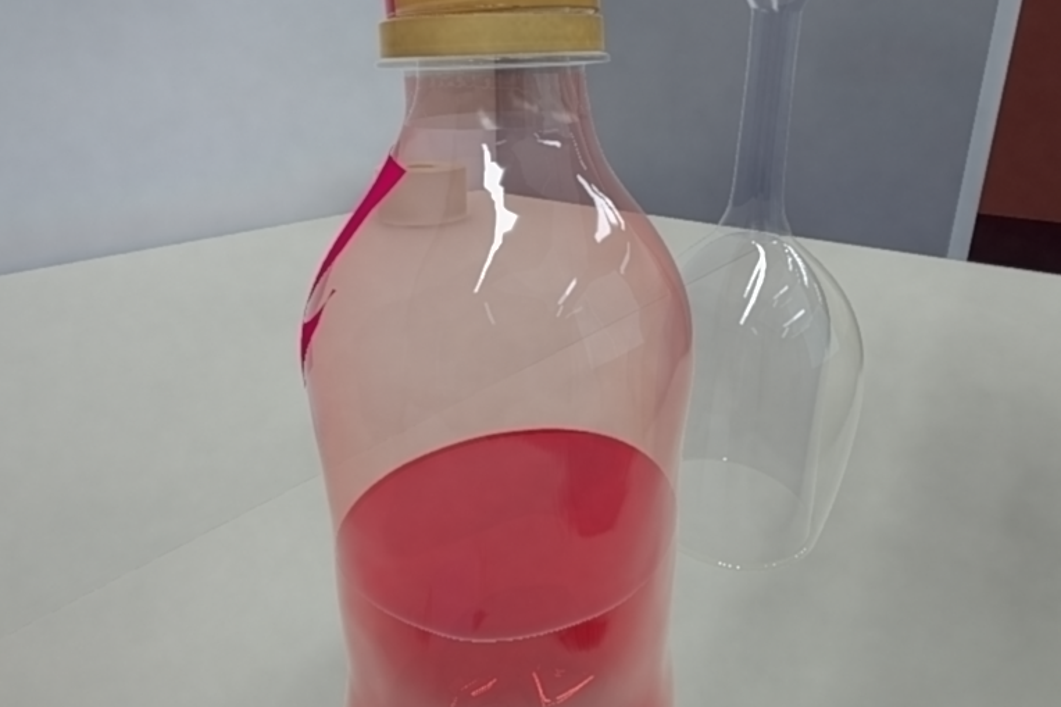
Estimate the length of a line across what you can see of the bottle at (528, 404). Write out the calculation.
Real size ≈ 5.1 cm
Endpoints: (310, 404), (688, 404)
Apparent size = 688 - 310 = 378 px
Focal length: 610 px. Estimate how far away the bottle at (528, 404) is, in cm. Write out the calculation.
Distance from the camera = focal length · real size / apparent size = 610 · 5.1 / 378 = 8.2 cm
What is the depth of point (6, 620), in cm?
16.4
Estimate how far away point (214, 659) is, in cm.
15.3
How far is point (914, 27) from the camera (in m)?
0.568
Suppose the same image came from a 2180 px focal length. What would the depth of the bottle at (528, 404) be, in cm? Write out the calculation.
Distance from the camera = focal length · real size / apparent size = 2180 · 5.1 / 378 = 29.4 cm
